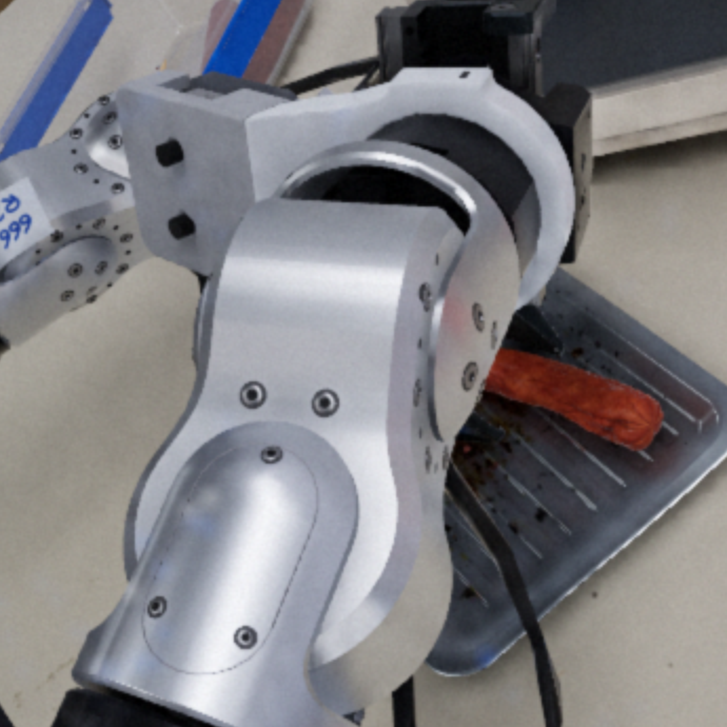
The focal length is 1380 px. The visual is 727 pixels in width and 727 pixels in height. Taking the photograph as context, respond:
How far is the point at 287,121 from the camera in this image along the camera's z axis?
0.332m

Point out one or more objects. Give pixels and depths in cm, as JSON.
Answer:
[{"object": "red sausage", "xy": [580, 388], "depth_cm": 47.8}]

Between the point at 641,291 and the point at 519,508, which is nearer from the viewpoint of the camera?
the point at 519,508

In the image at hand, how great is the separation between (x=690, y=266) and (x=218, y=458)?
1.028ft

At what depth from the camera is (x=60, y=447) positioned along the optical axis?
0.640 metres

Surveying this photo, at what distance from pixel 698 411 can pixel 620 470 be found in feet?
0.107

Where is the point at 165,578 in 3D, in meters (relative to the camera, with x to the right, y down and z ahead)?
(-0.035, 0.038, 0.239)

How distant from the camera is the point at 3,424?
67.4 centimetres

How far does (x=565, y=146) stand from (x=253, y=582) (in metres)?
0.148

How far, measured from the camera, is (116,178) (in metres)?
0.531

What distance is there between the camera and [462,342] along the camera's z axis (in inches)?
10.46

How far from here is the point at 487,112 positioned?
1.047 ft

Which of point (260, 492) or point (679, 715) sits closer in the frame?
point (260, 492)

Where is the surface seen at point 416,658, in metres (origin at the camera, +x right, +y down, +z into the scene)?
(0.010, 0.057, 0.266)

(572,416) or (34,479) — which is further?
(34,479)

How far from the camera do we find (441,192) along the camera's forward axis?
0.297m

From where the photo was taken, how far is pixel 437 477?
279mm

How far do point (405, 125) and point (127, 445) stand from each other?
0.330 metres
